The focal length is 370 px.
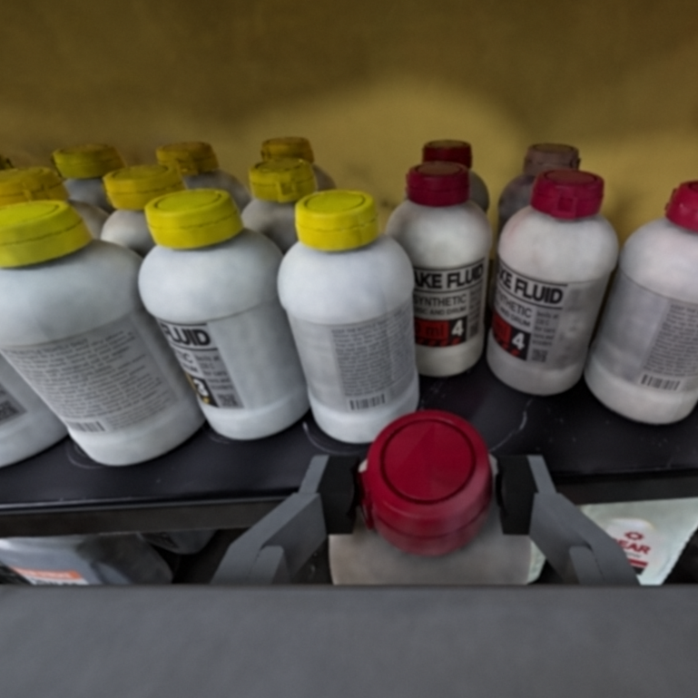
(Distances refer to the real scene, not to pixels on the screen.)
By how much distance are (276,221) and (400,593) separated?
0.748ft

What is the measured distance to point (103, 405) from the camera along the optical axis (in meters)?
0.255

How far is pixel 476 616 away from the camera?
72 mm

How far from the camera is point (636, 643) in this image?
61 millimetres

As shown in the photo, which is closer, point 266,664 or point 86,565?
point 266,664

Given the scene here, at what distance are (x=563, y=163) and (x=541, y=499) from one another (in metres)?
0.251

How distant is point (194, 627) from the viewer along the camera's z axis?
8.4cm

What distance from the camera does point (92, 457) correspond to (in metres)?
0.295

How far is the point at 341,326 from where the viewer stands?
198mm

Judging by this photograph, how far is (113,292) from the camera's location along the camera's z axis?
227 millimetres

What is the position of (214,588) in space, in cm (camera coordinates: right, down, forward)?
(-2.3, 4.7, 9.1)

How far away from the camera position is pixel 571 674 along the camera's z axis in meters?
0.061

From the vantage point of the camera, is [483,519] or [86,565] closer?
[483,519]

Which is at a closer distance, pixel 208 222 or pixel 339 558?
pixel 339 558

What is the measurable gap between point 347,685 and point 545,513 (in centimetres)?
6.4

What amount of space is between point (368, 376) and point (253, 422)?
3.57 inches

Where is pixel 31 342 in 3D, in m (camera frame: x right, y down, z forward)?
(-0.140, -0.008, 0.222)
